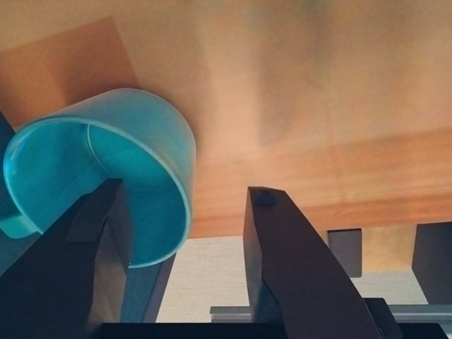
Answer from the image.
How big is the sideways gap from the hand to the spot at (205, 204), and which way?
Right by 6 mm
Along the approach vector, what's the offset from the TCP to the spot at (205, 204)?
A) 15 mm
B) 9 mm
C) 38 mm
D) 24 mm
C)
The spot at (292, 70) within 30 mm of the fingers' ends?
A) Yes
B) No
B)
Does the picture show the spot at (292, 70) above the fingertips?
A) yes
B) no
A)
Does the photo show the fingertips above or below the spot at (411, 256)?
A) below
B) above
B)
